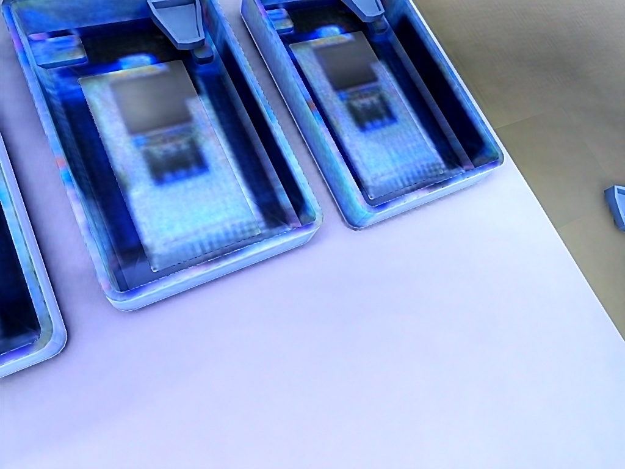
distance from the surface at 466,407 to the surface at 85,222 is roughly 142mm
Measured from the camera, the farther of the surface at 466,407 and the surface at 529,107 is the surface at 529,107.
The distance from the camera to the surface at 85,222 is 126mm.
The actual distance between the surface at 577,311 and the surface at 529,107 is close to 105mm.
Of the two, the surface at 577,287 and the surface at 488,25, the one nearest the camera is the surface at 577,287.
